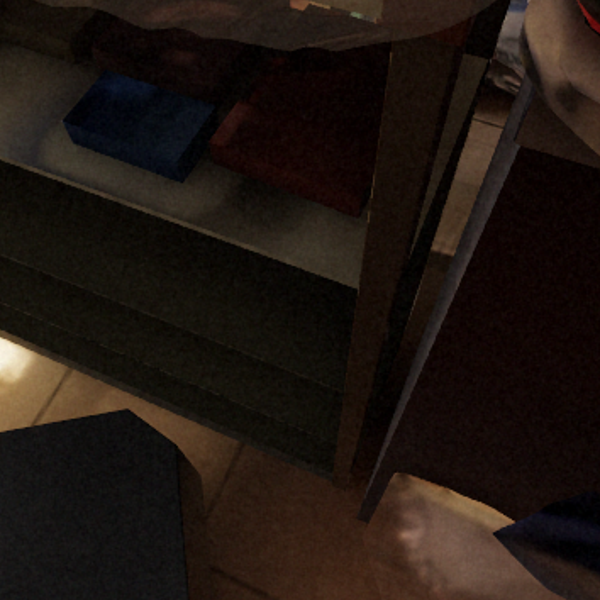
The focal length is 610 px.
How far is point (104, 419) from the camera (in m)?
0.826
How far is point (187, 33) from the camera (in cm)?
49.7
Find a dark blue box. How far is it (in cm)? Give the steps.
Pixel: (133, 122)
Endpoints: (126, 162), (154, 86)
Apparent size = sqrt((154 - 126)^2 + (162 - 86)^2) = 81 px
Real size: about 6.3 cm
Distance = focal length * real size / apparent size = 610 * 6.3 / 81 = 47.4 cm
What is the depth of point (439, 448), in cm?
50.6
